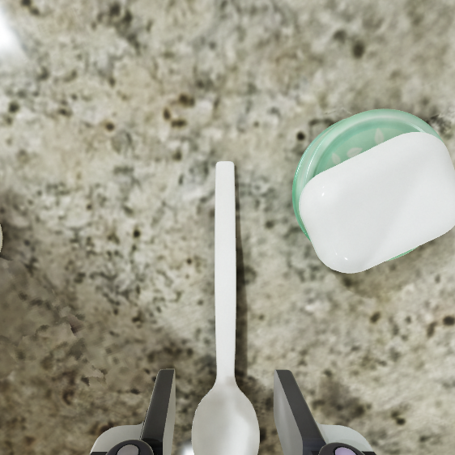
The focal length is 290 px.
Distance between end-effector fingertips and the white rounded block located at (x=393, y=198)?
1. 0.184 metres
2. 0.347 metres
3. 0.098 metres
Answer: 3
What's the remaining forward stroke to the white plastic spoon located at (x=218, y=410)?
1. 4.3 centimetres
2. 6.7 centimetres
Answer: 1
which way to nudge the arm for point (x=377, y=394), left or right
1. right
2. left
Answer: 1
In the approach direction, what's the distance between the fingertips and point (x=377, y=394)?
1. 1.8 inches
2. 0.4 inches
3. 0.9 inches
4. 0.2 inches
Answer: 1
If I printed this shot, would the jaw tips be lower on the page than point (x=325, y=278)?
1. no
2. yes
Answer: 2
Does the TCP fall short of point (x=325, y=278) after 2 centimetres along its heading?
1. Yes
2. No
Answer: 1
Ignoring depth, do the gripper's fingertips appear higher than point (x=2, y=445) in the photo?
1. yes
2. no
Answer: 1
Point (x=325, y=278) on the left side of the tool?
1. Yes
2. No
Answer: 2
